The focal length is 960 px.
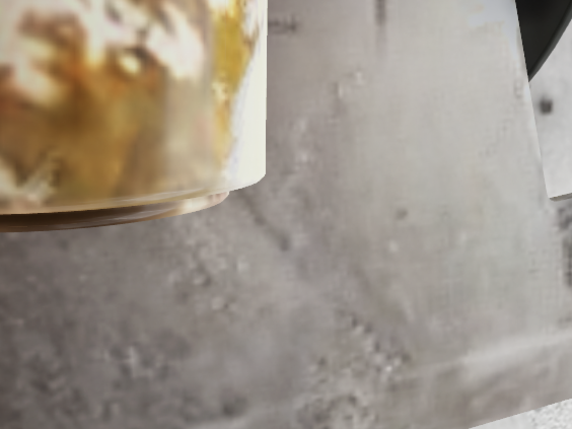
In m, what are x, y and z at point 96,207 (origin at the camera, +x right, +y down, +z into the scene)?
(-0.029, -0.001, 0.147)

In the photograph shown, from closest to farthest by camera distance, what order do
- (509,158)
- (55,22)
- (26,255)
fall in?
1. (55,22)
2. (26,255)
3. (509,158)

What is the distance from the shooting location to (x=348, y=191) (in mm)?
241

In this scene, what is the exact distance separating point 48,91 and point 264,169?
50 mm

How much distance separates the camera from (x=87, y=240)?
22.8cm

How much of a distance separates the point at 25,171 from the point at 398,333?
132 mm

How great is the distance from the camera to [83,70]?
142 mm

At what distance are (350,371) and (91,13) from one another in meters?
0.136

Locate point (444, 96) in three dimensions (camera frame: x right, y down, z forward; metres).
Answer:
(0.040, -0.030, 0.243)

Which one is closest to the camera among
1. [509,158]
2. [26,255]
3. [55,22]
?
[55,22]

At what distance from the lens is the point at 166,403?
9.38 inches

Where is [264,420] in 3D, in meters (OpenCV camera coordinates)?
(-0.006, 0.053, 0.245)

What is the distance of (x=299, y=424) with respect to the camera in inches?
9.73

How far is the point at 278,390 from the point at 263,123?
0.302ft

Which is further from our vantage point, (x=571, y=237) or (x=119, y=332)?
(x=571, y=237)

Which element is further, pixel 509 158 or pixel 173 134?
pixel 509 158

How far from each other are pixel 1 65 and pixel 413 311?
0.141 meters

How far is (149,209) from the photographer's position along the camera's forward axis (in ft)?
0.519

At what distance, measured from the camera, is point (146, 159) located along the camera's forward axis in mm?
149

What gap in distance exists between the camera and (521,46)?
24.6 centimetres

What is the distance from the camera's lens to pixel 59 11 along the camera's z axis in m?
0.140

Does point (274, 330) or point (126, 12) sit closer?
point (126, 12)

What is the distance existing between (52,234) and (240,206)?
45 millimetres
